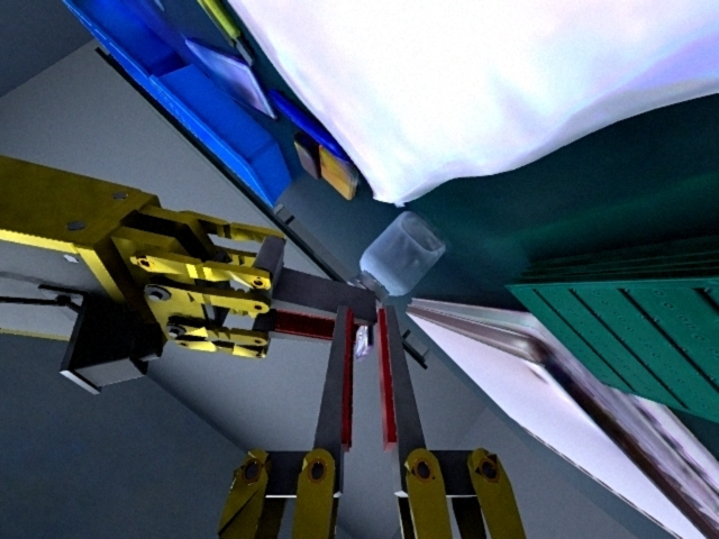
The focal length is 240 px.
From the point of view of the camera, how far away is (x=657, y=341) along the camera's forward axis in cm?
12.4

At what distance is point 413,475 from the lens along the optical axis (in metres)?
0.070

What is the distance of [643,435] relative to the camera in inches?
8.90

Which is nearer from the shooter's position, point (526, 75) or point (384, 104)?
point (526, 75)

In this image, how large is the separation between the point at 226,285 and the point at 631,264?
22.3 centimetres

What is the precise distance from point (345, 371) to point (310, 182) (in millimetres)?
429

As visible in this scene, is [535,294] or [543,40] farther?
[535,294]

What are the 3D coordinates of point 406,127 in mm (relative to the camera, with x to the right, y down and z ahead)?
(27, -81, 135)

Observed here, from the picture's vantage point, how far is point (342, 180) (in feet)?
1.012

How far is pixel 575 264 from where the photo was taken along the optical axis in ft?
0.510

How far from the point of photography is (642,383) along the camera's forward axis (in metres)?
0.158

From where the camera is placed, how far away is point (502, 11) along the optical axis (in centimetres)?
7.3

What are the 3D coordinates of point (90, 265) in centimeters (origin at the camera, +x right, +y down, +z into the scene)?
(-10.6, -0.2, 9.3)

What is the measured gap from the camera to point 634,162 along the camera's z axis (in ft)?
0.343

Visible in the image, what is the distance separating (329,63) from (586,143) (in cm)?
14.3

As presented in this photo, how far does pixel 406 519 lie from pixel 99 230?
0.157 meters

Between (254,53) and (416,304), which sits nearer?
(254,53)
